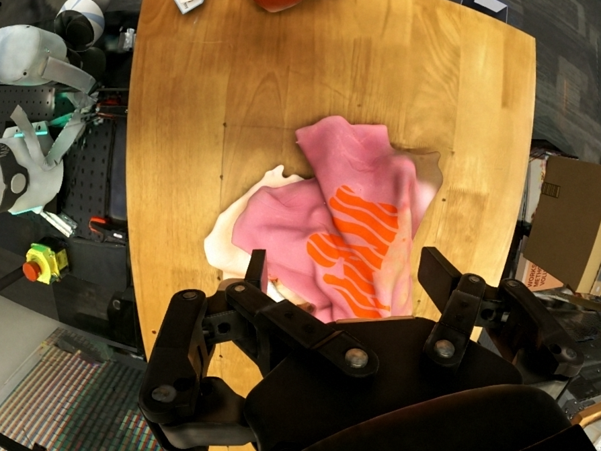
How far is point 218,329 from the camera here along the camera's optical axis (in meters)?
0.112

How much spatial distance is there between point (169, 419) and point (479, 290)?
11.8cm

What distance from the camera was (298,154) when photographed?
0.373 metres

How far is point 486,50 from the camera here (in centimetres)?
32.9

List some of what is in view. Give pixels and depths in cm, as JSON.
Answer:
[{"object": "closed cardboard box", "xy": [585, 234], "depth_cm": 53.3}, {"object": "white rounded equipment", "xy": [17, 60], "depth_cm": 23.3}, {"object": "emergency stop button", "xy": [55, 262], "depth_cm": 49.1}]

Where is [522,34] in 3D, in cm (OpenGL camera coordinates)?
(34.6, 30.0, -31.7)

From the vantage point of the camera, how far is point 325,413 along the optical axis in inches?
2.46

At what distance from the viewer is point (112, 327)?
4.821 feet

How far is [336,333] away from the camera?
81 mm

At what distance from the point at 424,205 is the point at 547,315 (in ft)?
0.937

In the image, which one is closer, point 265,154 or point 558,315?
point 265,154

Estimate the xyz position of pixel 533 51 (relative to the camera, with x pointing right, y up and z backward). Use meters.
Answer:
(0.368, 0.278, -0.324)

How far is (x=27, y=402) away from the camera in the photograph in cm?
83.2

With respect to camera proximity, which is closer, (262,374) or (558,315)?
(262,374)

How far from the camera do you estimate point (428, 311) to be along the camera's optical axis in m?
0.439

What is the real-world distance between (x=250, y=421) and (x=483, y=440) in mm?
53

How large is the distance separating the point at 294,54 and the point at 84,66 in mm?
377
